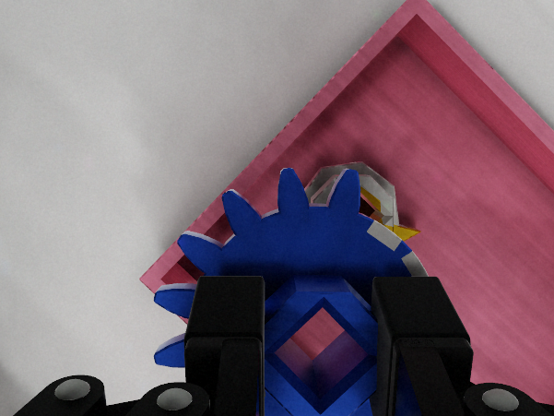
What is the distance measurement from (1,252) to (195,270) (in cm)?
4.5

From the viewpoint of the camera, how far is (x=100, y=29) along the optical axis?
14.9 cm

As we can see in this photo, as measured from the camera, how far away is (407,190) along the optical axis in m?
0.148

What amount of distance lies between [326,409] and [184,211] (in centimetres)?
7.4

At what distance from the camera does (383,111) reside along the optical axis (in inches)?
5.77

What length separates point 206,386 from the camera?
7.3 cm

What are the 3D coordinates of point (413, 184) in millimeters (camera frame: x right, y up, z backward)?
(30, 5, -148)

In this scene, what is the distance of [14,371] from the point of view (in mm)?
155

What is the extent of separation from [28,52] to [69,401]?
10.5cm

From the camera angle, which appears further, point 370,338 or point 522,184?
point 522,184

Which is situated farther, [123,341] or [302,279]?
[123,341]

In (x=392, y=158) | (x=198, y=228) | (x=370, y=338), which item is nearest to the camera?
(x=370, y=338)

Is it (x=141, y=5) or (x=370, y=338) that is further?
(x=141, y=5)

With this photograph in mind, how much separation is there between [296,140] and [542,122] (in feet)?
0.162

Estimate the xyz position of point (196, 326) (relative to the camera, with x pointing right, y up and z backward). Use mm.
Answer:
(-9, -14, -79)

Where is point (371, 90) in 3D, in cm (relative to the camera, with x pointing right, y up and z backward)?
(2.0, 2.5, -14.6)

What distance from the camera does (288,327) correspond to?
0.087m

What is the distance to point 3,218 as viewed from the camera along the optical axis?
6.00 inches

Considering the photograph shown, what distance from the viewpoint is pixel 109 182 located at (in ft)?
0.498

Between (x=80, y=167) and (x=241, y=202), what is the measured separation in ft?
0.218

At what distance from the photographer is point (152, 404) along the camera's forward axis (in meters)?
0.065

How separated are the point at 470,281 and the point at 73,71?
0.099 metres

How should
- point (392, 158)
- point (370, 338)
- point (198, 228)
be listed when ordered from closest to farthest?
point (370, 338), point (198, 228), point (392, 158)
